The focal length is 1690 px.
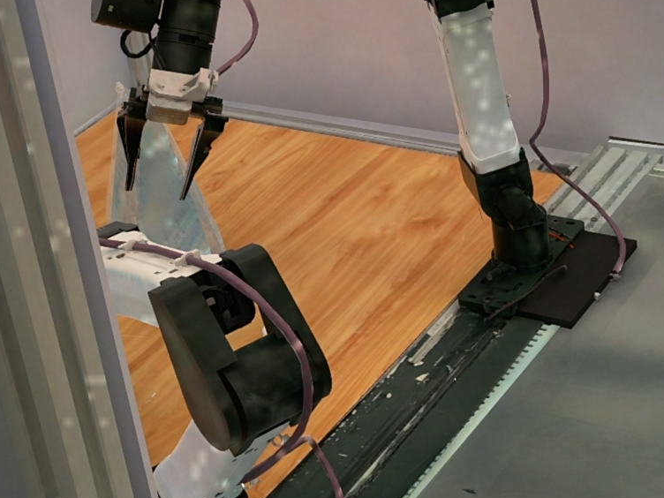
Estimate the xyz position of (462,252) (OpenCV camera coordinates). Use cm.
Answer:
(15.4, 0.4, 199.4)

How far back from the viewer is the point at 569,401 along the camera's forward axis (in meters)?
1.715

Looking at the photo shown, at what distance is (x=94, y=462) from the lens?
894 mm

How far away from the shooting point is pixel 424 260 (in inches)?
78.33

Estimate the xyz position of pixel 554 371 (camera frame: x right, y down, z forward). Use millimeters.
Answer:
(232, 128, 1763)

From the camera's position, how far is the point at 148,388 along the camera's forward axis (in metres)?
1.832

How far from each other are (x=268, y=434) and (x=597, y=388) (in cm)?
55.4

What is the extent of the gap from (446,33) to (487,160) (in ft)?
0.513

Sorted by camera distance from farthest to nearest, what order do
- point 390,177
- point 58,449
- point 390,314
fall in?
point 390,177 → point 390,314 → point 58,449

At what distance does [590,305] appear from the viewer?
185.8 cm

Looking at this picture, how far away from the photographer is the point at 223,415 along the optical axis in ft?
3.907

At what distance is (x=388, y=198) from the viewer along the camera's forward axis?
2129 mm

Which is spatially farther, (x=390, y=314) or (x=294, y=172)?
(x=294, y=172)

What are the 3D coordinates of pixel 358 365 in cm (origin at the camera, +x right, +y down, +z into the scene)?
(2.8, 12.5, 182.1)

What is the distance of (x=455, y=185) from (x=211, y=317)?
3.170ft

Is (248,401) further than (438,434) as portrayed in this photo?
No

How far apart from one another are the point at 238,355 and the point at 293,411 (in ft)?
0.189

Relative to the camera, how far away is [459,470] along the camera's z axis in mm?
1642

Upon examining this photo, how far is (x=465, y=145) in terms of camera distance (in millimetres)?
1836

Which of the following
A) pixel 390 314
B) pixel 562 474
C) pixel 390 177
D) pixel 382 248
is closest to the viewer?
pixel 562 474

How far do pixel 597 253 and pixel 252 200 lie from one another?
47.5cm

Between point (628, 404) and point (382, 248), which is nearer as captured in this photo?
point (628, 404)

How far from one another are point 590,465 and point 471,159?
1.260 feet
